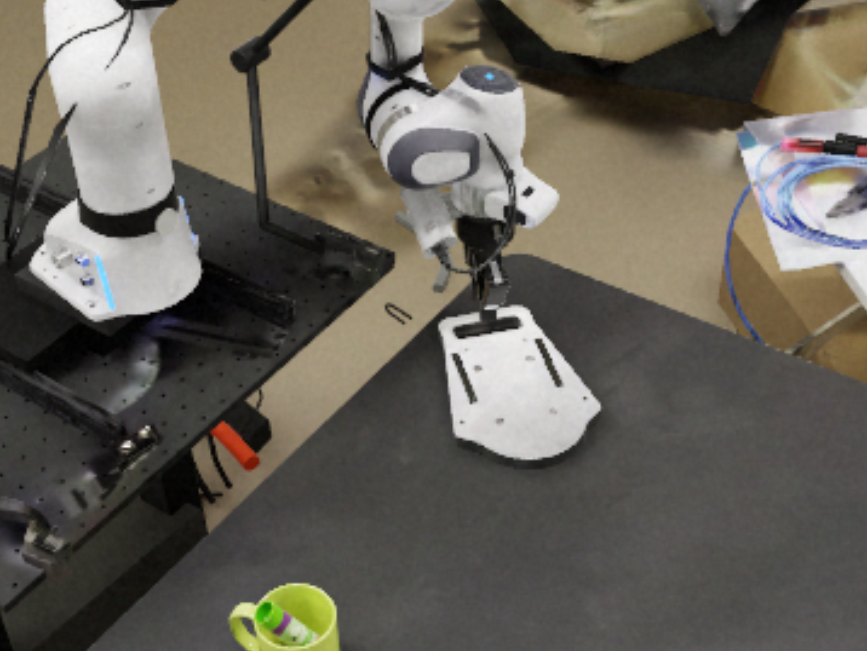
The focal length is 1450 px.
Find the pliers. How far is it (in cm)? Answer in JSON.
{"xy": [853, 194], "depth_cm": 212.5}
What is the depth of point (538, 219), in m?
1.754
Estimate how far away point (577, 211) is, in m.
3.299
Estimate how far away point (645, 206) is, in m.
3.294
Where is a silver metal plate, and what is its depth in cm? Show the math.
Location: (517, 386)
Edges: (450, 399), (578, 379)
Size in the image = √((578 - 450)² + (399 - 379)²) = 130 px
Actual size ≈ 16.5 cm
Depth = focal length × actual size / size in the image = 1450 × 16.5 / 130 = 184.0 cm
